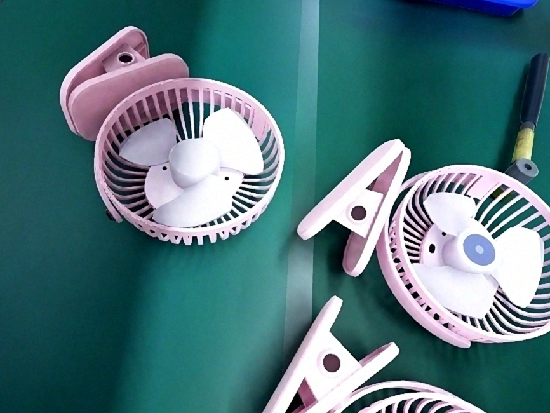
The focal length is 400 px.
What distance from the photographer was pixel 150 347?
331mm

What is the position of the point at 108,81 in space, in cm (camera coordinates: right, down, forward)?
(-14.5, -10.9, 35.3)

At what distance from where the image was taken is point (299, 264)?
0.380 meters

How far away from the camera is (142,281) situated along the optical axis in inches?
13.98

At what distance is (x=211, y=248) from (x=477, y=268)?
0.236 meters

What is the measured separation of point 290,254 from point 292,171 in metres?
0.093

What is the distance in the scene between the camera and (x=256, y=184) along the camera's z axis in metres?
0.414

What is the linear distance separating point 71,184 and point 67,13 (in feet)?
0.784

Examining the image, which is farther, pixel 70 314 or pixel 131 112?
pixel 131 112

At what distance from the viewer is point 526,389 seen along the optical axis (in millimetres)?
351

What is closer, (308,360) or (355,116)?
(308,360)

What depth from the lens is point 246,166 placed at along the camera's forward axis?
0.375m

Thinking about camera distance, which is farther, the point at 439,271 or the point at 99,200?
the point at 99,200

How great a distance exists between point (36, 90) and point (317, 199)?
321mm

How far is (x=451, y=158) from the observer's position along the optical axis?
0.460 metres

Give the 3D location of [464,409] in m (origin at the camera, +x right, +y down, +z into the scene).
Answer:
(0.136, 0.145, 0.282)

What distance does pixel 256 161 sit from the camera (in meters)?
0.376
